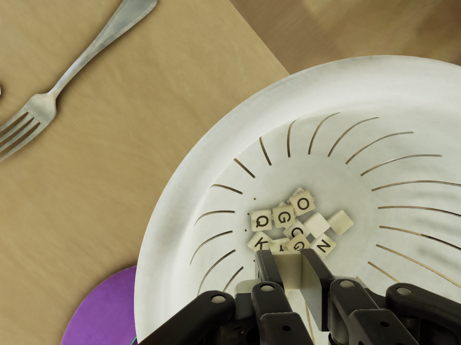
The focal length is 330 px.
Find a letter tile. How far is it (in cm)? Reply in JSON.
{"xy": [303, 200], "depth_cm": 30.5}
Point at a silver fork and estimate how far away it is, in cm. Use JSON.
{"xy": [130, 8], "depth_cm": 29.4}
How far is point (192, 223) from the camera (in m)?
0.212
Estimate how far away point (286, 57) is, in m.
1.062
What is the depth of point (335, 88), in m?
0.160
